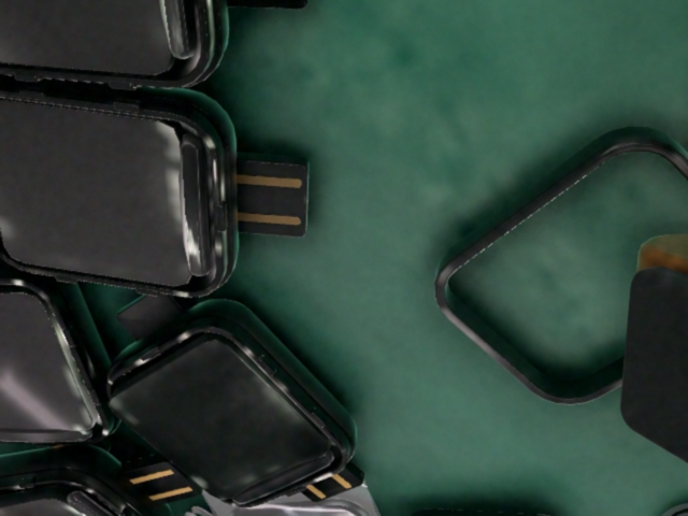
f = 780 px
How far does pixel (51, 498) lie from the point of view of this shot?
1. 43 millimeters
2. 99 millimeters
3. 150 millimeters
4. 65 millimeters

3.

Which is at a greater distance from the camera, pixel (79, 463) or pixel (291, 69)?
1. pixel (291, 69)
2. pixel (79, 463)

2.

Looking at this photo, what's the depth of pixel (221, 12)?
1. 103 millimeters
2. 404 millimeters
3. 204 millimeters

1.

